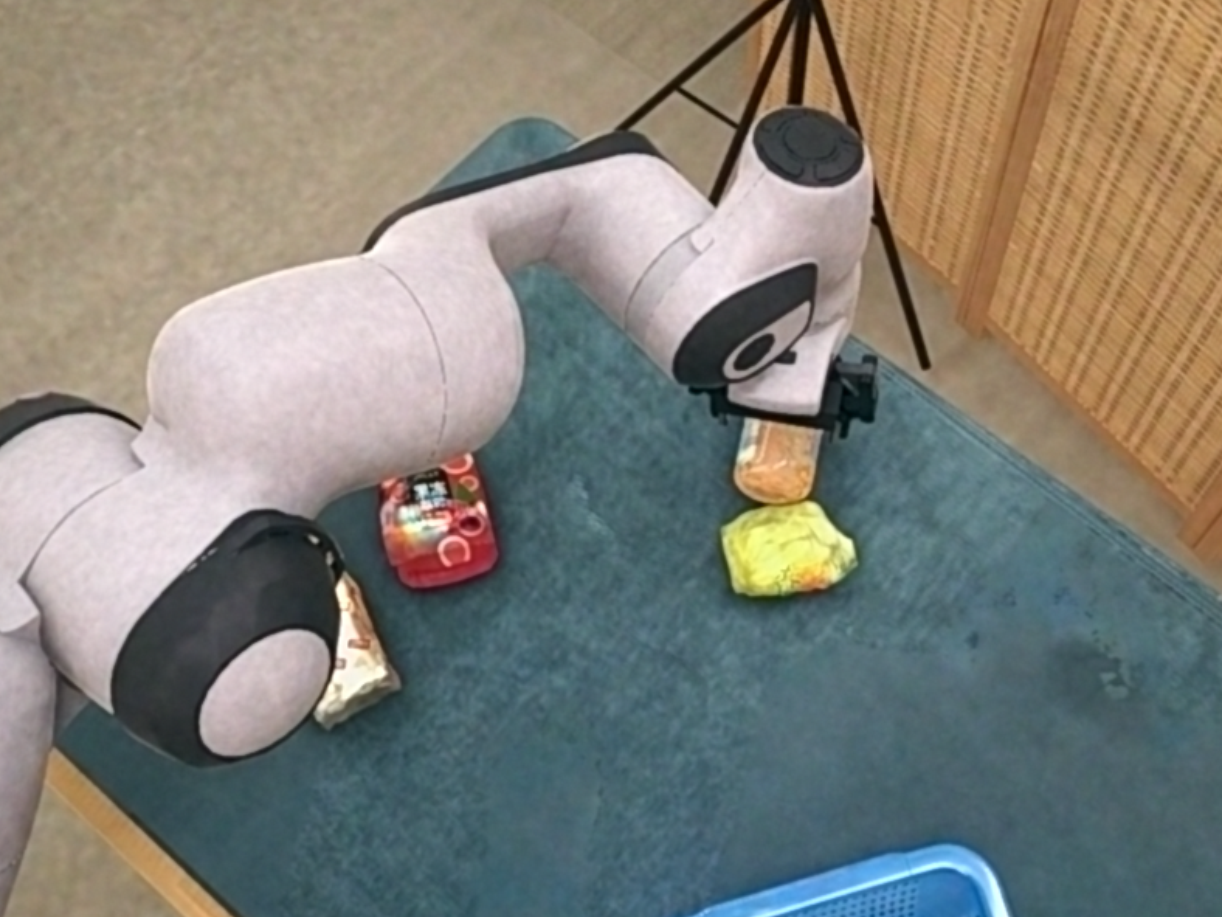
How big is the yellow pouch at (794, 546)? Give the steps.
Real span: about 10.2 cm
Edge pixels: (727, 560), (845, 537)
Span in the image = sqrt((845 - 727)^2 + (560 - 537)^2) = 120 px
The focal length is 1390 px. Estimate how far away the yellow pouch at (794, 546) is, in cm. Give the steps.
Depth = focal length * real span / span in the image = 1390 * 10.2 / 120 = 118.1 cm
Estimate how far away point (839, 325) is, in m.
0.94
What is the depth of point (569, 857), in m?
1.09
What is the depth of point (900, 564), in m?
1.18
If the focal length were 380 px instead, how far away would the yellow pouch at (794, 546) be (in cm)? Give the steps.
Depth = focal length * real span / span in the image = 380 * 10.2 / 120 = 32.3 cm
